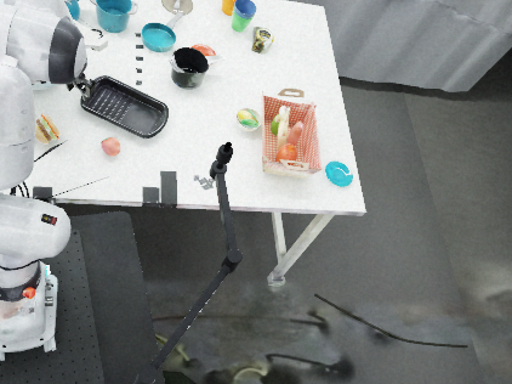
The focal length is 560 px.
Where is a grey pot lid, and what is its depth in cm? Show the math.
Pixel: (178, 3)
Edge pixels: (162, 5), (192, 5)
Size in the image = 192 - 162 = 30 px
Physical size ~ 10.5 cm
Distance = focal length * physical size / size in the image = 560 * 10.5 / 30 = 196.0 cm
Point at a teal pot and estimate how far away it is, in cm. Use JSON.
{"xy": [115, 11], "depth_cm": 186.8}
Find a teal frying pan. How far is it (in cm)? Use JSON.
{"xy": [164, 39], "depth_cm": 187.4}
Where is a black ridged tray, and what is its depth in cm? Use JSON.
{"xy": [115, 109], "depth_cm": 169.4}
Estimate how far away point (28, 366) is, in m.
1.28
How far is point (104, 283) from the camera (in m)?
1.44
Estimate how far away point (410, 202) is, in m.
2.88
